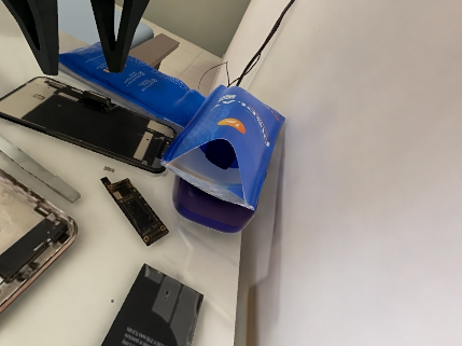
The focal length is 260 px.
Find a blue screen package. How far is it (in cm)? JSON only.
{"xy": [242, 118], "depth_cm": 19.1}
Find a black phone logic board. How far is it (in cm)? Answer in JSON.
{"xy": [135, 212], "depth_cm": 18.7}
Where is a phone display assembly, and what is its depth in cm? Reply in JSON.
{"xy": [127, 146], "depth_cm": 23.5}
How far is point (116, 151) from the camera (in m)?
0.224
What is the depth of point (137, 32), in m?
1.179
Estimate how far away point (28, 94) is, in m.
0.232
